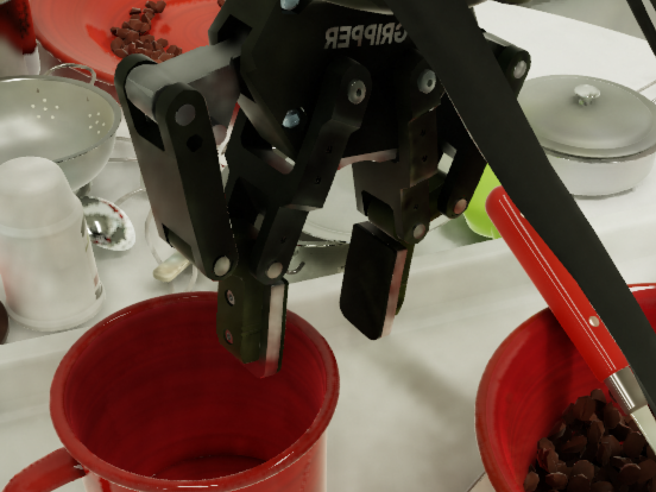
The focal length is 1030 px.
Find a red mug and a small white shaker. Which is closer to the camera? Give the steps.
Red mug: pixel (221, 486), depth ≈ 29.9 cm
Small white shaker: pixel (50, 275), depth ≈ 44.7 cm
Comparison: 29.9 < 44.7
Closer: red mug
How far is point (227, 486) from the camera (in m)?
0.300
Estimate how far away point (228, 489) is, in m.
0.300
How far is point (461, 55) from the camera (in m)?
0.139
